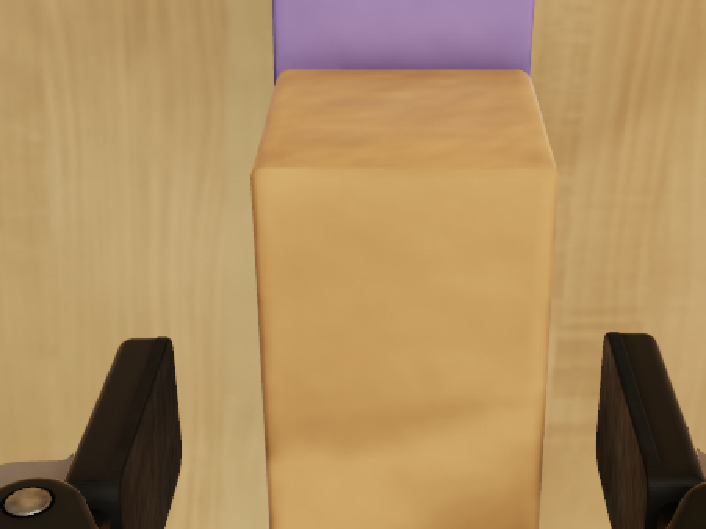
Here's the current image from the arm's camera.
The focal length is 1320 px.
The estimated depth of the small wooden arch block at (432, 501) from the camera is 17.6 centimetres.
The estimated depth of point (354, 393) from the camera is 16.9 centimetres.
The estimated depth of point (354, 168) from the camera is 15.5 centimetres.
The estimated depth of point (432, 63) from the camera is 18.8 centimetres.
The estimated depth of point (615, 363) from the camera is 17.1 centimetres.
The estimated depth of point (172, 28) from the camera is 37.7 centimetres.
